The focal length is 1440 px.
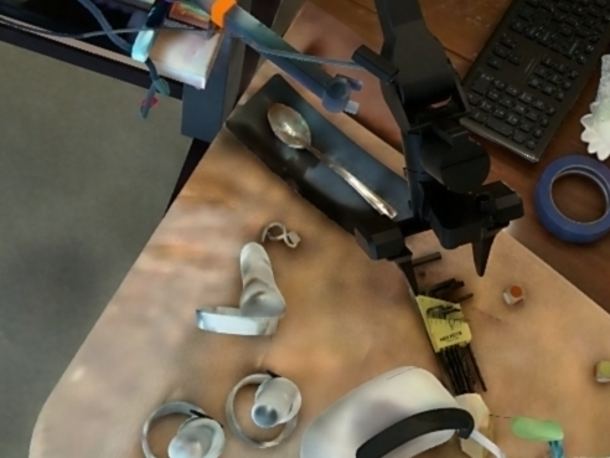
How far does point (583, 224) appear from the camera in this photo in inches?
70.54

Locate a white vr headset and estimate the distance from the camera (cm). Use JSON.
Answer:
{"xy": [406, 430], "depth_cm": 159.2}

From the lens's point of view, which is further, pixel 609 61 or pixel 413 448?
pixel 609 61

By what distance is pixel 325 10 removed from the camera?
1.908 meters

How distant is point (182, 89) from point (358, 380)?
94.7cm

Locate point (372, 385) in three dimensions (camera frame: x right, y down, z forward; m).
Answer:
(0.076, 0.175, 1.622)

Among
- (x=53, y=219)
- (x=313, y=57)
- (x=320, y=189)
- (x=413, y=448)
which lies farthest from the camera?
(x=53, y=219)

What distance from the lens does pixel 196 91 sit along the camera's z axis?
2388 millimetres

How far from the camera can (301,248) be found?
1768 millimetres

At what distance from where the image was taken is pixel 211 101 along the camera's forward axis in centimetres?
240.4

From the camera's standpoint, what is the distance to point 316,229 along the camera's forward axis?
5.838 ft

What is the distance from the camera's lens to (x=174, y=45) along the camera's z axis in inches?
72.06

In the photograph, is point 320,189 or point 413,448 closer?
point 413,448

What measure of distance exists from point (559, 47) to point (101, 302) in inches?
39.59

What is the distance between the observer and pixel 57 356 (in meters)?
2.481

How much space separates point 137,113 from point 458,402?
1180mm

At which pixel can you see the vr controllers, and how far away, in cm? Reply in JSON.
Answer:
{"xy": [256, 276], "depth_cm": 169.2}

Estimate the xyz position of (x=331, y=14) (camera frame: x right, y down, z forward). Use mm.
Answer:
(35, -284, 1907)

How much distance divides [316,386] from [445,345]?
16.1 centimetres

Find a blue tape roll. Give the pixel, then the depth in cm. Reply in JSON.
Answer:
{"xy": [583, 169], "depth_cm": 182.9}
